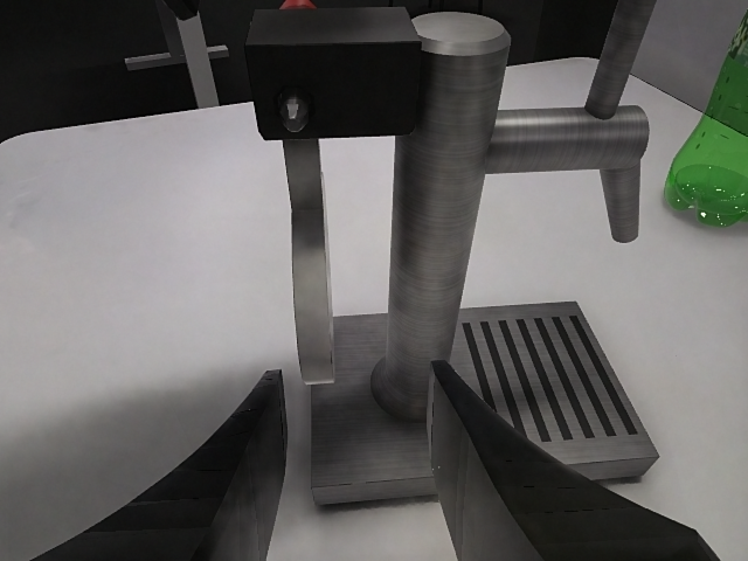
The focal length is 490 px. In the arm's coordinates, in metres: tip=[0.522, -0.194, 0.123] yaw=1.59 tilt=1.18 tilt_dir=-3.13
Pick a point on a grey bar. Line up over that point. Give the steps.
Grey bar: at (302, 200)
Spot straight below the gripper: (360, 534)
Offset right in the picture ~ -0.013 m
Offset up in the picture ~ 0.047 m
Picture right, in the arm's axes = (cos(yaw), sin(yaw)) = (cos(1.59), sin(1.59)) = (-0.019, 1.000)
Picture up, in the arm's axes = (-sin(yaw), cos(yaw)) = (-1.000, -0.019)
Move = offset right * picture right + offset up * picture up = -0.013 * (-0.019, 1.000) + 0.047 * (-1.000, -0.019) = (-0.047, -0.014) m
New position = tip + move = (0.522, -0.194) + (-0.047, -0.014) = (0.475, -0.208) m
Length of the move = sqrt((-0.047)**2 + (-0.014)**2) = 0.049 m
Already lined up (within 0.02 m)? 0.049 >= 0.02, so no
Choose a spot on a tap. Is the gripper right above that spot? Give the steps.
Tap: at (586, 418)
Spot straight below the gripper: (360, 534)
Offset right in the picture ~ 0.094 m
Offset up in the picture ~ 0.033 m
Picture right, in the arm's axes = (cos(yaw), sin(yaw)) = (cos(1.59), sin(1.59)) = (-0.019, 1.000)
Picture up, in the arm's axes = (-sin(yaw), cos(yaw)) = (-1.000, -0.019)
Move = offset right * picture right + offset up * picture up = 0.094 * (-0.019, 1.000) + 0.033 * (-1.000, -0.019) = (-0.035, 0.093) m
New position = tip + move = (0.522, -0.194) + (-0.035, 0.093) = (0.487, -0.101) m
Length of the move = sqrt((-0.035)**2 + 0.093**2) = 0.099 m
Lined up (within 0.02 m)? 0.099 >= 0.02, so no
